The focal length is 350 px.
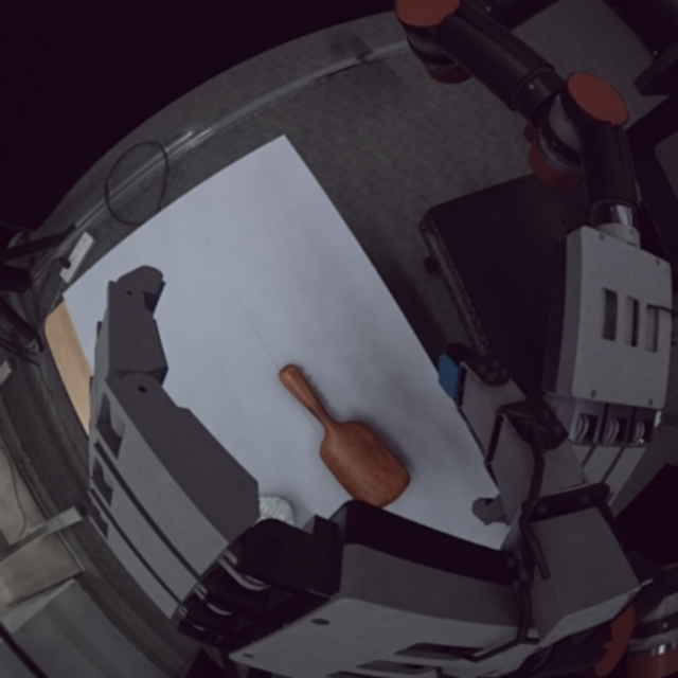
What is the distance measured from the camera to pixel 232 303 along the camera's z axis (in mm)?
503

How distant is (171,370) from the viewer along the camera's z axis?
0.50m

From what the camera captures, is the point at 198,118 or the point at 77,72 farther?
the point at 198,118

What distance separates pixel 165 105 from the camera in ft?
3.66

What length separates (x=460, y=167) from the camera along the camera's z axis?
1111 millimetres

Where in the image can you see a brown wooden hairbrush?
(368, 462)

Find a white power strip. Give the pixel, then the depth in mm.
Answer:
[78,254], 1084 mm

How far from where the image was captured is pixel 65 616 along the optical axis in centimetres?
82.5

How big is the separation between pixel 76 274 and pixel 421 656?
1533mm

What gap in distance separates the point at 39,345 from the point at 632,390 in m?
1.67

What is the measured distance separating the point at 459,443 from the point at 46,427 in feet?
5.20

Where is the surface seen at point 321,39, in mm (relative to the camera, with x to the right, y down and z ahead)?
(-76, -1304, 1127)

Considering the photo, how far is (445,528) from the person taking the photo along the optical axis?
1.621 feet

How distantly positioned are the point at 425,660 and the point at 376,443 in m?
0.37

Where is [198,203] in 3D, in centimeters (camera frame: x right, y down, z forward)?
(-22.8, -21.9, 50.6)

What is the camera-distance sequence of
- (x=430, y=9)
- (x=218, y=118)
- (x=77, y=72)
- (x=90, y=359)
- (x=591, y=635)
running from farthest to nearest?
(x=218, y=118) → (x=77, y=72) → (x=90, y=359) → (x=430, y=9) → (x=591, y=635)

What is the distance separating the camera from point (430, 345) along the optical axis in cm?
109.9

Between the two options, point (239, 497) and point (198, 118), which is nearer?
point (239, 497)

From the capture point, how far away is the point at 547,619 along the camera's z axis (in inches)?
2.69
